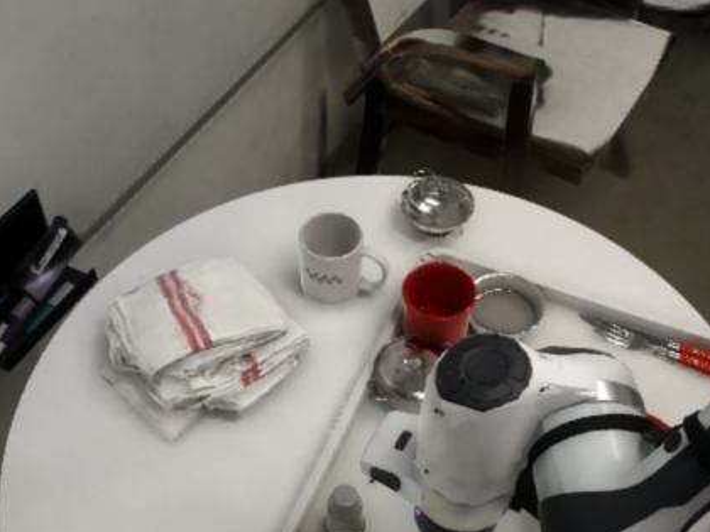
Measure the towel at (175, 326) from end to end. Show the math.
Real size ≈ 20.7 cm
Edges: (110, 356), (263, 287)
Size in pixels = √((263 - 110)² + (356 - 287)²) = 168 px
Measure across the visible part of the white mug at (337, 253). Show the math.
Real size ≈ 11.9 cm
Edges: (323, 212), (353, 297)
Size in pixels = √((353 - 323)² + (297 - 212)²) = 90 px
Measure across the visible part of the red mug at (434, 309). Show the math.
Real size ≈ 9.7 cm
Edges: (428, 337), (445, 263)
Size in pixels = √((445 - 428)² + (337 - 263)²) = 76 px
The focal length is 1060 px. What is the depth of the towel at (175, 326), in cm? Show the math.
Depth = focal length · real size / size in pixels = 1060 · 20.7 / 168 = 130.6 cm
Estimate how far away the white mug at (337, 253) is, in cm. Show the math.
Depth = focal length · real size / size in pixels = 1060 · 11.9 / 90 = 140.2 cm
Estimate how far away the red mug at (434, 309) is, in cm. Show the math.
Depth = focal length · real size / size in pixels = 1060 · 9.7 / 76 = 135.3 cm
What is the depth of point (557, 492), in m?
0.783
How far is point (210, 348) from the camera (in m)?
1.260
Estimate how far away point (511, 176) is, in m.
2.075
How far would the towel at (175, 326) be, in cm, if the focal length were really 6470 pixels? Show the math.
Depth = focal length · real size / size in pixels = 6470 · 20.7 / 168 = 797.2 cm
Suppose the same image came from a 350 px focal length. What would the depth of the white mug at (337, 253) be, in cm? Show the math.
Depth = focal length · real size / size in pixels = 350 · 11.9 / 90 = 46.3 cm
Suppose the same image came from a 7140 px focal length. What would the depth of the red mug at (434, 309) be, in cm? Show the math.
Depth = focal length · real size / size in pixels = 7140 · 9.7 / 76 = 911.3 cm
